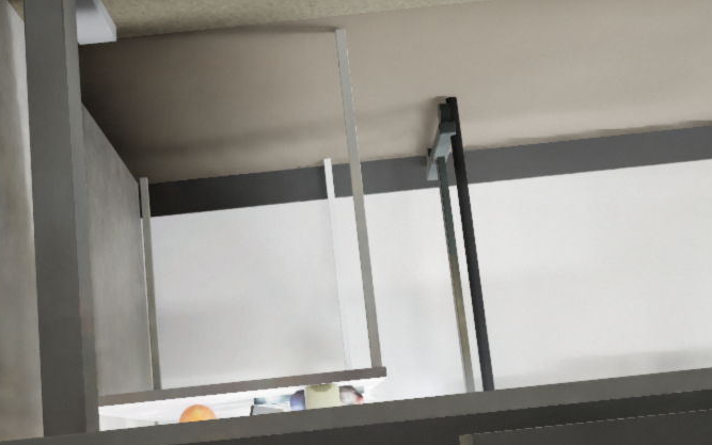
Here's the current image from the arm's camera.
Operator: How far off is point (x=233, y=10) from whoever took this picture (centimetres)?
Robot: 185.6 centimetres
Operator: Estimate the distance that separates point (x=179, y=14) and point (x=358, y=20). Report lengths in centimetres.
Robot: 35.1 centimetres
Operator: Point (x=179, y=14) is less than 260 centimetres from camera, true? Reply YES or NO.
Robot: YES
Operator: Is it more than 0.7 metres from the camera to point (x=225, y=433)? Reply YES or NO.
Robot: YES
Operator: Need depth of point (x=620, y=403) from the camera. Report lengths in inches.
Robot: 26.4 inches
